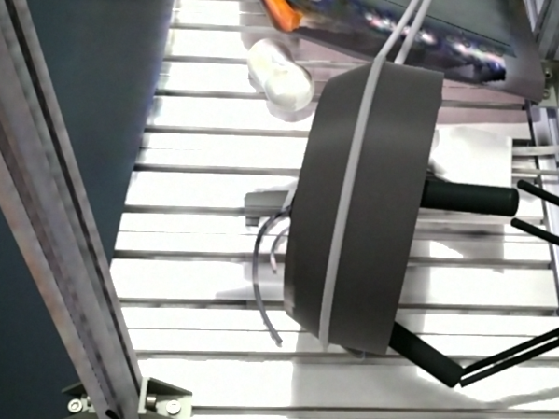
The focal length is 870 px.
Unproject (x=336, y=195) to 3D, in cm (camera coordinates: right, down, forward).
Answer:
(3.4, -0.8, 52.0)

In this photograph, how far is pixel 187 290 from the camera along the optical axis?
0.730 m

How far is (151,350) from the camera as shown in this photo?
0.703m

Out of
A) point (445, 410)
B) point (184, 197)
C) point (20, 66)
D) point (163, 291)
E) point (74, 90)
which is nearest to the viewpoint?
point (20, 66)

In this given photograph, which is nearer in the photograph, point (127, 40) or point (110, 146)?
point (110, 146)

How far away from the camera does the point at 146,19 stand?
0.893 metres

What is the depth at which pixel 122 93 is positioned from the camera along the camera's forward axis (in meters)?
0.839

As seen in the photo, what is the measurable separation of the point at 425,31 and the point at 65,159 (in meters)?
0.455

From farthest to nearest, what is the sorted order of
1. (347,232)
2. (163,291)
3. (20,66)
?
(163,291) > (347,232) > (20,66)

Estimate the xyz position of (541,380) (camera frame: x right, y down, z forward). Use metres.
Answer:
(0.210, 0.137, 0.687)

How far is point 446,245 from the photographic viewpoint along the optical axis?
75.4 centimetres

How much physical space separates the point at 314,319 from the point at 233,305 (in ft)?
0.549

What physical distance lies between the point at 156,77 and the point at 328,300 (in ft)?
1.259

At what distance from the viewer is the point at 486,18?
82.3cm

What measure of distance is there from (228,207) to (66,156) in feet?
1.208

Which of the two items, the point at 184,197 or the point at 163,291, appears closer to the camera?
the point at 163,291

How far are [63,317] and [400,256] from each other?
0.198 metres

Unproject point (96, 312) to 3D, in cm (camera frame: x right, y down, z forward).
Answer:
(-10.2, 5.7, 50.2)

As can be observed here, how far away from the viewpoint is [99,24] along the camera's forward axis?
88.8 centimetres

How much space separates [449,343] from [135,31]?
0.441 m

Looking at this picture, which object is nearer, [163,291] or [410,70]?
[410,70]

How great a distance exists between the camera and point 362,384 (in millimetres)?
685

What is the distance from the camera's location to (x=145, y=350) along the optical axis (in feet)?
2.306
